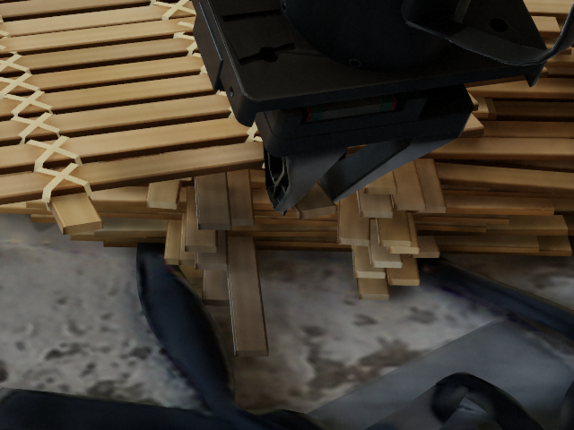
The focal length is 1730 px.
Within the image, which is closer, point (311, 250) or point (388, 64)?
point (388, 64)

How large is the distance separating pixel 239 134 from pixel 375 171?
0.075 meters

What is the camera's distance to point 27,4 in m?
0.712

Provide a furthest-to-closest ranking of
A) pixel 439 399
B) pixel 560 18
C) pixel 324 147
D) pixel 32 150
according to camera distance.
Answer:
pixel 560 18, pixel 439 399, pixel 32 150, pixel 324 147

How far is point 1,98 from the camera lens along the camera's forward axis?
64.6cm

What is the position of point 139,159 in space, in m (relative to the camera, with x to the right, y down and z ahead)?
(-0.052, -0.020, 0.612)

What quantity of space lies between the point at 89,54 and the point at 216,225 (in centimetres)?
9.1

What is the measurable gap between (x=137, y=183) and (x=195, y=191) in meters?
0.168

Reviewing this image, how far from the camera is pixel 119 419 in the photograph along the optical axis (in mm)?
696

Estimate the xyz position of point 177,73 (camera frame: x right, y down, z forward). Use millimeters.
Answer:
(-43, -55, 669)

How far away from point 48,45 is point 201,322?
141mm

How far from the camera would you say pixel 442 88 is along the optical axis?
540 mm

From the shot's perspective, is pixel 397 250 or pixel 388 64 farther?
pixel 397 250

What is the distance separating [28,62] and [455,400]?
21.2 centimetres

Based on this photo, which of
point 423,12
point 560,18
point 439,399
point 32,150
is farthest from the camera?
point 560,18

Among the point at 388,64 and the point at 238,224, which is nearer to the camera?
the point at 388,64

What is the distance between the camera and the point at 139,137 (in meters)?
0.624

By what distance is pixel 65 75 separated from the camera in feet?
2.169

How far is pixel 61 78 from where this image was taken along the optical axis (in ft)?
2.163

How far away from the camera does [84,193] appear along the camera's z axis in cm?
59.6

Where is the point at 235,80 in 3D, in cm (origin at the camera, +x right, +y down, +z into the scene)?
(-1.5, -3.9, 50.3)

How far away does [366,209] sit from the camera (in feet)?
2.358

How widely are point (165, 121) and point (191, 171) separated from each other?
0.037m
